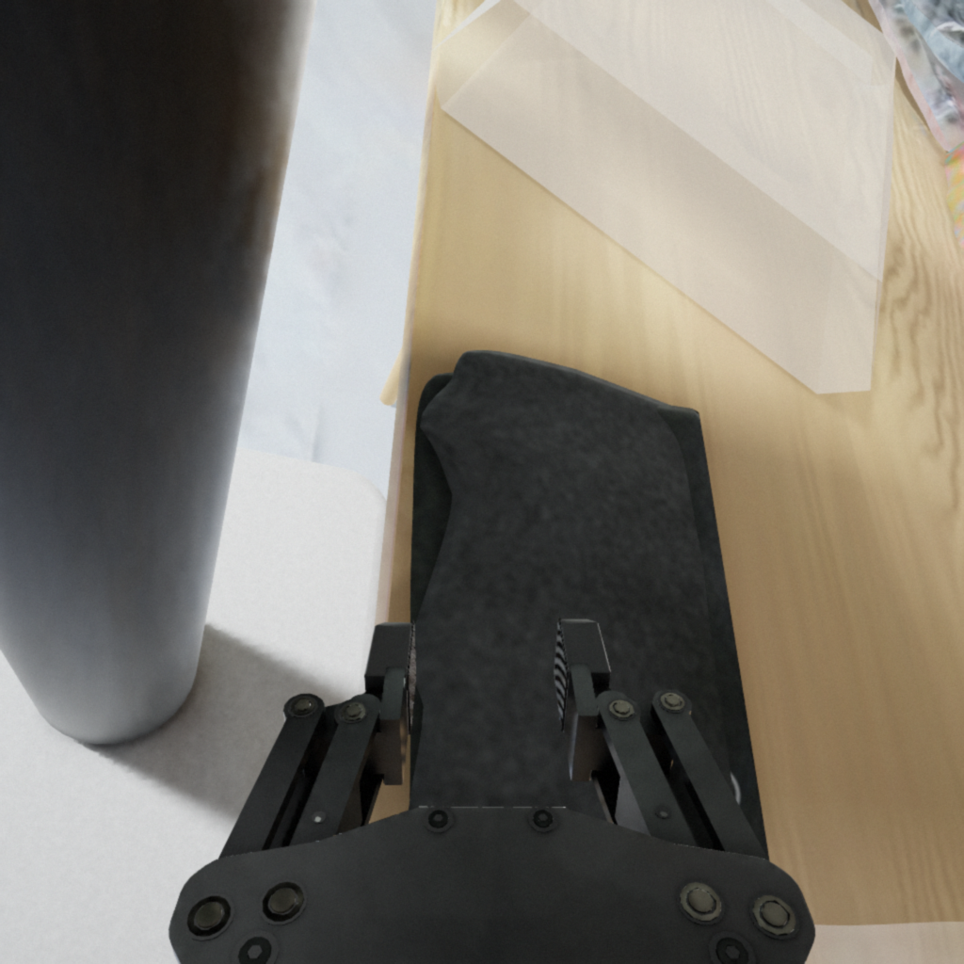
<question>Homework: in the wrist camera image, how far above or below the gripper axis is the clear plastic bag located at [650, 134]? In metres, please. Answer in a sentence.</question>
<answer>Viewed through the wrist-mounted camera, the clear plastic bag located at [650, 134] is displaced vertically from the gripper's boresight by 0.075 meters up.</answer>
<question>Do I correct left or right to get aligned with the clear plastic bag located at [650, 134]? Answer in a sentence.</question>
<answer>In this image, the clear plastic bag located at [650, 134] sits on the gripper's right.</answer>
<question>How far away is the surface at [204, 140] from the hand's fingertips? In metres, please. Answer in a sentence.</question>
<answer>The separation between the fingertips and the surface at [204, 140] measures 0.121 meters.</answer>
<question>What up/down adjustment of the end effector, in its own frame, centers it on the surface at [6, 359]? In metres, please. Answer in a sentence.</question>
<answer>On the wrist cam picture, the surface at [6, 359] is away from where the fingers aim, vertically, by 0.054 meters up.</answer>
<question>vertical gripper-frame offset to the surface at [142, 290]? In metres, please. Answer in a sentence.</question>
<answer>To bring the jaws onto the surface at [142, 290] vertically in the wrist view, the gripper should travel 0.070 meters up.</answer>
<question>Range to the clear plastic bag located at [650, 134]? In metres, please. Answer in a sentence.</question>
<answer>The scene depth at the clear plastic bag located at [650, 134] is 0.448 meters.</answer>
<question>what sideways move puts the gripper in line with the surface at [142, 290]? In metres, please. Answer in a sentence.</question>
<answer>Measured left/right from the fingertips, the surface at [142, 290] sits 0.079 meters to the left.</answer>
